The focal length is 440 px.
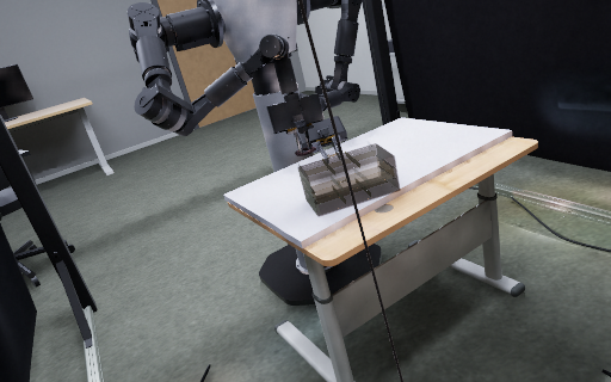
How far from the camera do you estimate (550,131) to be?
213.2cm

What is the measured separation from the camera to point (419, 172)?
126.9 cm

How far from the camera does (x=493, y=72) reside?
88.81 inches

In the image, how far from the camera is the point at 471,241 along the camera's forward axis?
1500mm

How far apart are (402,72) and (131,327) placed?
209.5 cm

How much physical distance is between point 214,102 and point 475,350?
1096mm

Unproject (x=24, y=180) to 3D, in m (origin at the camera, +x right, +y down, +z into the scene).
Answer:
(-1.177, -0.043, 1.863)

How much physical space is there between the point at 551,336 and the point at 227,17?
4.806ft

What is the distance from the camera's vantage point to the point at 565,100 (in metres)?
1.993

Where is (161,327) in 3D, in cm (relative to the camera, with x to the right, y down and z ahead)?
(-61.3, 58.3, 189.7)

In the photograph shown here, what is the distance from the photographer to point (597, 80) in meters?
1.849

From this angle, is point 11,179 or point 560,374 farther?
point 11,179

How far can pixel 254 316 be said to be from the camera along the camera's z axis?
1.816 meters

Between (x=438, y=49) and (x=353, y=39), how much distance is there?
0.946 metres

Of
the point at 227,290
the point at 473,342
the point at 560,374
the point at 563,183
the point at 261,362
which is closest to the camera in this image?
the point at 560,374

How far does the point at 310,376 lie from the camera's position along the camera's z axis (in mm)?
1458

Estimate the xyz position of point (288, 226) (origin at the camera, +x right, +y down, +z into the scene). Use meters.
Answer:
(-0.045, 0.091, 1.150)

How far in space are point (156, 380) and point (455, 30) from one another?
213.0 cm

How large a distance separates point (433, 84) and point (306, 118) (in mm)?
1662

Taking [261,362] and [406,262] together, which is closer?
[406,262]

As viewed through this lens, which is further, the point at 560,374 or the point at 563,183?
the point at 563,183

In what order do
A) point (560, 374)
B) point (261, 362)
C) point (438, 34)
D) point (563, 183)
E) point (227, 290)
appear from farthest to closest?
point (438, 34) → point (563, 183) → point (227, 290) → point (261, 362) → point (560, 374)

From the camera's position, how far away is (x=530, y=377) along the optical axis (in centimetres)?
126.6
